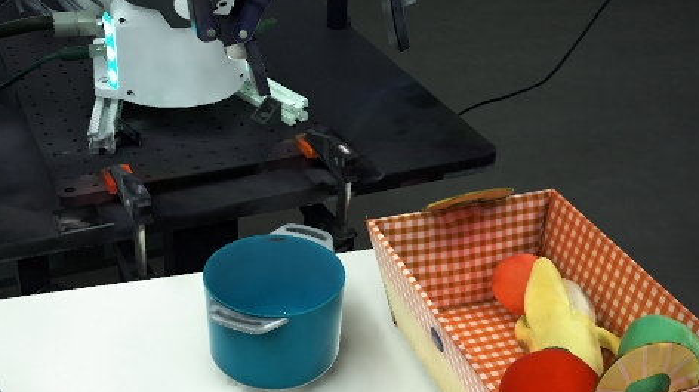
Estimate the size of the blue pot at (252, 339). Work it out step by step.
Actual span ≈ 13.4 cm
Edge pixels: (270, 233), (283, 388)
Apparent span = √((283 − 270)² + (388 − 233)²) = 156 px
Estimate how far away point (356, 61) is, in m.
1.324
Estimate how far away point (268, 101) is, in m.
1.142
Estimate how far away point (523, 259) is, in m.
0.882
